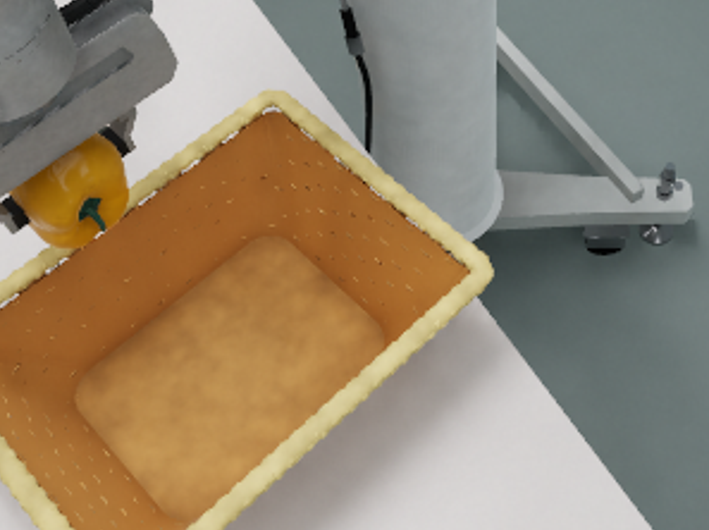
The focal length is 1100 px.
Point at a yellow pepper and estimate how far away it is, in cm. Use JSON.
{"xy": [84, 204], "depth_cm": 72.6}
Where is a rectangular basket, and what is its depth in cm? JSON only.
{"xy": [151, 387], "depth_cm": 82.4}
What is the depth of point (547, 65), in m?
1.99
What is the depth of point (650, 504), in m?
1.50
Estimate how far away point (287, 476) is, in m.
0.78
